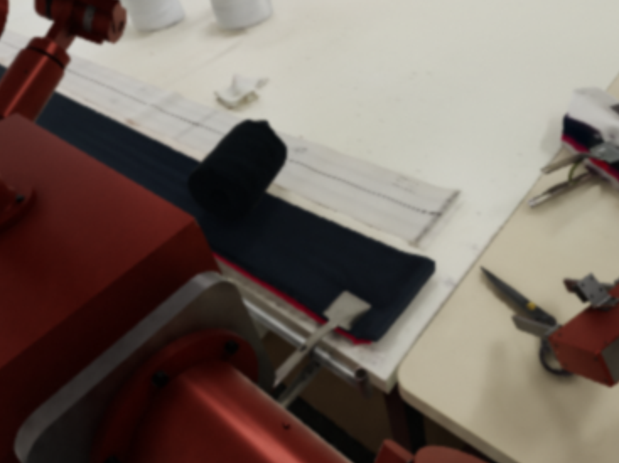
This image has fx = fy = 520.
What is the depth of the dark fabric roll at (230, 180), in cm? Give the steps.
True size ≈ 20.1 cm
Opposite edges: (204, 210), (274, 132)
Apparent size = √((274 − 204)² + (210 − 132)²) = 105 px
Distance from the camera = focal length × true size / apparent size = 520 × 20.1 / 105 = 99.5 cm
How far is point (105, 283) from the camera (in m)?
0.314
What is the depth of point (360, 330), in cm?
77.1
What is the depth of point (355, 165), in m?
1.105
